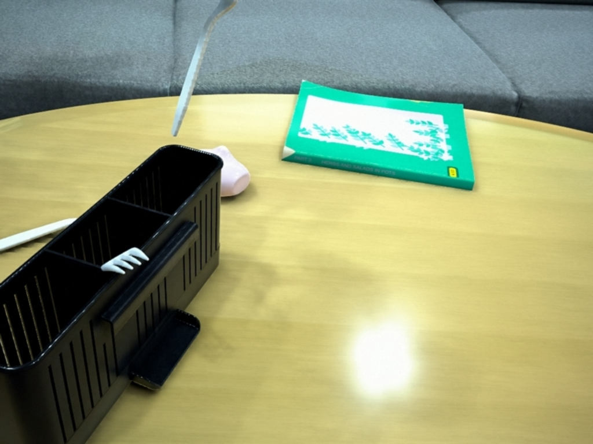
Operator: The plastic utensil at [223, 6] or the green book at [374, 135], which one's closer?
Robot: The plastic utensil is closer.
Operator: How much distance separates the camera from the surface at [284, 106]? A rough figure will do.
Robot: Approximately 87 cm.
Operator: How much farther into the scene does the white fork at [29, 237] lie than the surface at [6, 416]? A rough figure will do.
Robot: 21 cm.
Operator: Which is closer to the camera if you compare the surface at [398, 31] and the surface at [330, 354]?
Robot: Going with the surface at [330, 354].
Operator: Measured from the camera, is the surface at [590, 3] farther than the surface at [396, 37]?
Robot: yes
Operator: How far is the white fork at [29, 237] to the green book at [374, 135]? A rough figure will do.
Robot: Close to 43 cm.
Operator: Please report the distance between the lens and the surface at [574, 388]. A rough figure will do.
Robot: 52 cm, roughly.
